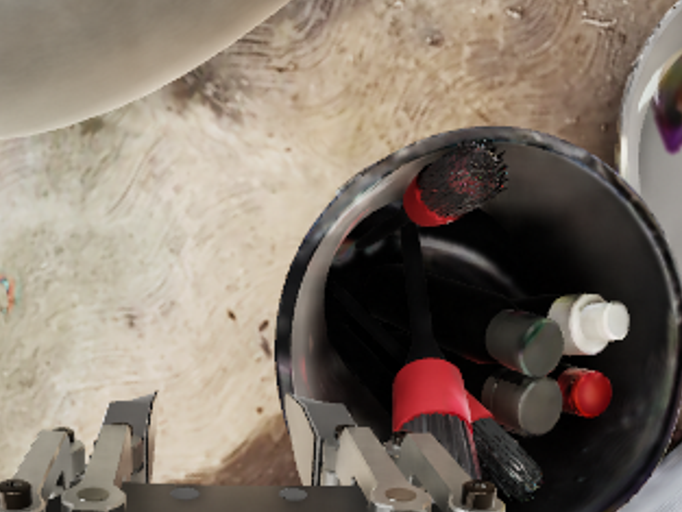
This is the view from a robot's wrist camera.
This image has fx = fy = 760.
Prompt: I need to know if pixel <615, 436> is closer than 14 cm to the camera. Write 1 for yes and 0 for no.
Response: 0

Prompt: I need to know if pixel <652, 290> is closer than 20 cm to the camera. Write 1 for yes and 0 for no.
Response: 0

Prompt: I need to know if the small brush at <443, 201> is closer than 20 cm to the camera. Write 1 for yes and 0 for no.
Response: 0

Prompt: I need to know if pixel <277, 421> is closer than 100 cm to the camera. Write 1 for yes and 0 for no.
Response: 1

